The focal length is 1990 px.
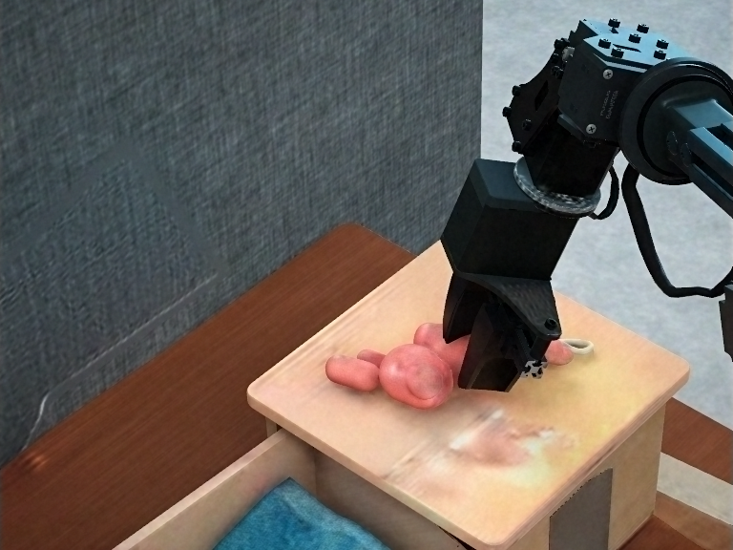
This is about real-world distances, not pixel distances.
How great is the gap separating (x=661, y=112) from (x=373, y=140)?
46.4 cm

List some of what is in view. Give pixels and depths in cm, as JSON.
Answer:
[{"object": "pink plush toy", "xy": [411, 370], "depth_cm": 91.6}]

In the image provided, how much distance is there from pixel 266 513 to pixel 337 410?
0.202 feet

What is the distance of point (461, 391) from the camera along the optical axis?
0.947m

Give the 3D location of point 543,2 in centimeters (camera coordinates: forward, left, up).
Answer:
(263.5, -23.4, 36.0)

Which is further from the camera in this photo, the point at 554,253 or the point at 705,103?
the point at 554,253

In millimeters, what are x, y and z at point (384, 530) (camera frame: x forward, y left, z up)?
(950, -8, -122)

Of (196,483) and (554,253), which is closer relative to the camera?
(554,253)

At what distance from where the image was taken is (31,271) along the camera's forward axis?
3.327 ft

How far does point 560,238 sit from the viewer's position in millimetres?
868

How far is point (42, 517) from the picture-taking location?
1032mm

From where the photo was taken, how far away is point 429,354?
928mm

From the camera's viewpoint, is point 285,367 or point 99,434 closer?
point 285,367

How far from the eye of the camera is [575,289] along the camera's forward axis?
2.199 metres

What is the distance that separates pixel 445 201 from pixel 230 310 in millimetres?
206

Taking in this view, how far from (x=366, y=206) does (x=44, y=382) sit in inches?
10.14

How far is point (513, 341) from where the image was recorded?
2.885ft

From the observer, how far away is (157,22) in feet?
3.296
